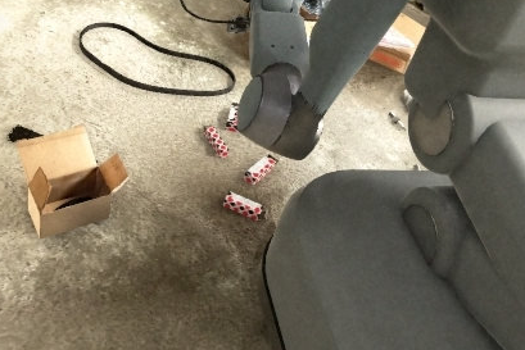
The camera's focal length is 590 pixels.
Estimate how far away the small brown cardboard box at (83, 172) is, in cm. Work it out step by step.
Actual span ≈ 19.2 cm
Opposite edges: (28, 190), (121, 161)
Span in pixels = √((121 − 28)² + (190 − 161)²) = 97 px
Depth = focal length × actual span ÷ span in pixels = 590 × 19.2 ÷ 97 = 116.8 cm
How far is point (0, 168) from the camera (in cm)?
127.1
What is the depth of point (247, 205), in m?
1.271
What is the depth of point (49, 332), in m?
0.999
